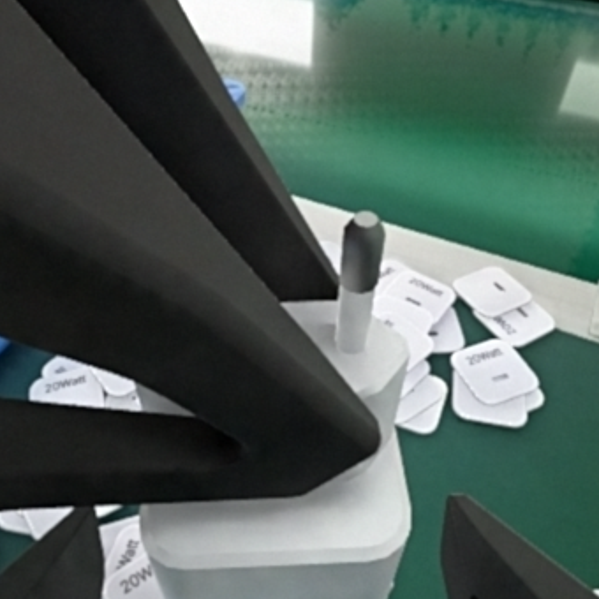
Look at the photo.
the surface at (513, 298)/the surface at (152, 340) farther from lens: the surface at (513, 298)
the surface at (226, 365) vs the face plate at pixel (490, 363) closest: the surface at (226, 365)
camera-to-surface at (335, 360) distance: 0.070 metres
